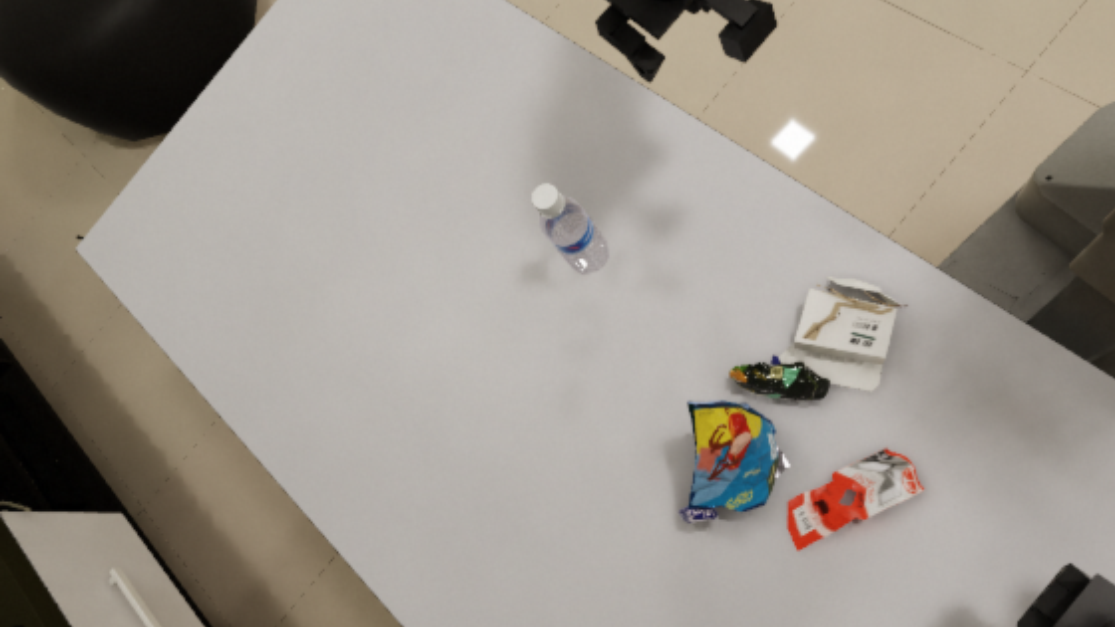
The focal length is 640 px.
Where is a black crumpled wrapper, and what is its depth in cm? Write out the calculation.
Position in the image: (783, 383)
Edge pixels: (735, 382), (830, 382)
Apparent span = 830 - 735 = 95 px
Physical span ≈ 10.8 cm
Distance = focal length · physical span / apparent span = 640 · 10.8 / 95 = 72.8 cm
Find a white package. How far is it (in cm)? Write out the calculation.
Position in the image: (823, 337)
Edge pixels: (800, 318), (887, 345)
Apparent span = √((887 - 800)² + (345 - 318)²) = 91 px
Physical span ≈ 10.0 cm
Distance = focal length · physical span / apparent span = 640 · 10.0 / 91 = 70.3 cm
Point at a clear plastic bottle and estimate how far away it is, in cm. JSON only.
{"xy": [578, 229], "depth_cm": 74.8}
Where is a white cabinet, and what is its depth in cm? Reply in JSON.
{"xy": [106, 574], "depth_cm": 129.5}
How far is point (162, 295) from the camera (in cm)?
103.8
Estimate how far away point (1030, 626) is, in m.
0.513
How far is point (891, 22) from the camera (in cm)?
163.2
